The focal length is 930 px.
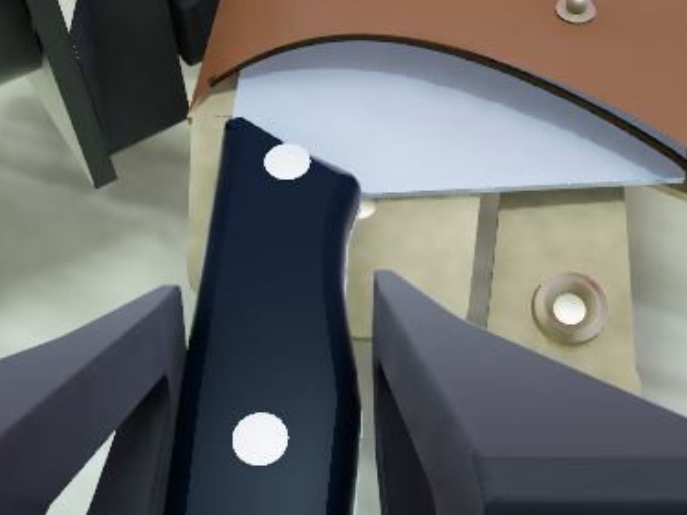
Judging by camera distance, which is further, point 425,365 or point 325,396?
point 325,396

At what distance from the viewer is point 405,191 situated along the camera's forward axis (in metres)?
0.157

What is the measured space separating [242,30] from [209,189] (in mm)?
35

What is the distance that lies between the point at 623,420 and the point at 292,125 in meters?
0.109

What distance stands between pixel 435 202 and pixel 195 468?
0.063 m

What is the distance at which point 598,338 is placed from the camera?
0.504ft

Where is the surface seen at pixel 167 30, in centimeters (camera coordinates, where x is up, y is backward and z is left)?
(4.9, -19.9, 3.8)

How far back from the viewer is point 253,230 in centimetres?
14.3

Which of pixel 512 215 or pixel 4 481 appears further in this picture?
pixel 512 215

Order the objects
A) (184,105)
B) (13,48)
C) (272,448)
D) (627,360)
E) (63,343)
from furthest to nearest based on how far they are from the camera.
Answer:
(184,105) → (13,48) → (627,360) → (272,448) → (63,343)

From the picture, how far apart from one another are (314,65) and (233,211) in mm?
42

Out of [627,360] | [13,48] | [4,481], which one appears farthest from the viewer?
[13,48]

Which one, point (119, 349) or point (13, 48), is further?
point (13, 48)

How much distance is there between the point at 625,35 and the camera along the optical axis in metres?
0.166

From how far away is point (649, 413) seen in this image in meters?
0.067

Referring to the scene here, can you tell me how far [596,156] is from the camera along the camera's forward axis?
0.161m

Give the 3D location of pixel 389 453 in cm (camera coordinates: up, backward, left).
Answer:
(-2.5, -11.7, -0.6)

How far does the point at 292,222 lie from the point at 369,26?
4.6cm

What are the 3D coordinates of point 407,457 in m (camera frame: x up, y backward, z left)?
(-0.025, -0.117, -0.008)

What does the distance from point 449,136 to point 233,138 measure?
0.126 feet

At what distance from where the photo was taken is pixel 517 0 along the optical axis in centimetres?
17.1

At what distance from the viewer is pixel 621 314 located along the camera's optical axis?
0.155 metres

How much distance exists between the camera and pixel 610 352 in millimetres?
153
